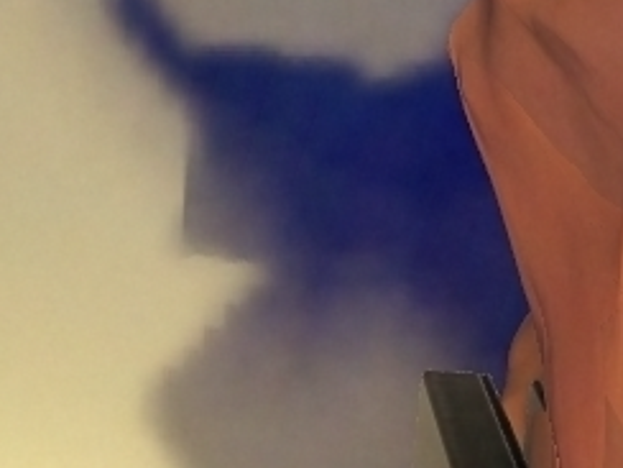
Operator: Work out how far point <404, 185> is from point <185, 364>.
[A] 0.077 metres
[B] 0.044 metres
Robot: [B]
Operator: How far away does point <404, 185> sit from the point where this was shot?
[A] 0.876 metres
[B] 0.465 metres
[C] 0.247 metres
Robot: [C]
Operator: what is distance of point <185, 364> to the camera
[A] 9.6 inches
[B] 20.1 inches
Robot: [A]
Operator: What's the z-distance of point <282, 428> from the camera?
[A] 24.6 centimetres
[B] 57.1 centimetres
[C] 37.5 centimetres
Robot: [A]
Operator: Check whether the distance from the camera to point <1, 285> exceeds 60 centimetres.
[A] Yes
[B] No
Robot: [B]
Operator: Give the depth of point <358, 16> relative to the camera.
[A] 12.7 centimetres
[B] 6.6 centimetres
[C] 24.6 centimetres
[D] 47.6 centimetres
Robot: [C]
